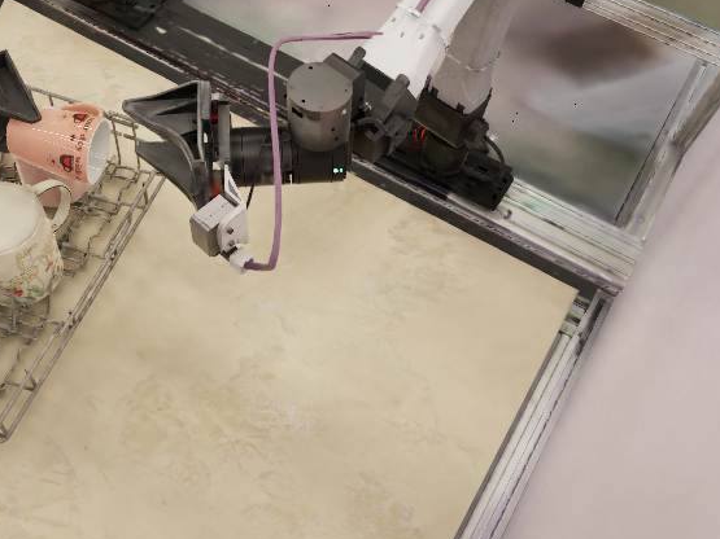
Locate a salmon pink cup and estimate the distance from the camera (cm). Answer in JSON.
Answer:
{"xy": [52, 145], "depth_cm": 75.5}

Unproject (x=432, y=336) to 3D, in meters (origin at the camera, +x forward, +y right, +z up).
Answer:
(0.972, 0.089, -0.083)

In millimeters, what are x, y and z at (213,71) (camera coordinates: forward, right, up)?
(1174, -221, 297)

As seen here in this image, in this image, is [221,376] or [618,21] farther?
[618,21]

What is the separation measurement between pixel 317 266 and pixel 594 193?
0.423 meters

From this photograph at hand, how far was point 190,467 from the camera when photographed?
2.741 ft

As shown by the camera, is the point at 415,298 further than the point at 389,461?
Yes

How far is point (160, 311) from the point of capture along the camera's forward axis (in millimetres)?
938

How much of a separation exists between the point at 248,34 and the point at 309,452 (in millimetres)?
697

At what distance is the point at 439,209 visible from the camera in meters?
1.102

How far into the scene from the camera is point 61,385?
86.7 centimetres

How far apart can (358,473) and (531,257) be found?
1.310ft

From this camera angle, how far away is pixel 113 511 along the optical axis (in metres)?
0.797

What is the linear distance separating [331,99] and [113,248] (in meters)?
0.354

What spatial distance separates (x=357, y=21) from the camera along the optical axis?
1.288 metres

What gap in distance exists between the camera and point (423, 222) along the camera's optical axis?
42.16 inches

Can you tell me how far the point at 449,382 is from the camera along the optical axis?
93.9 centimetres

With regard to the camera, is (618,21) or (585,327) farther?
(618,21)
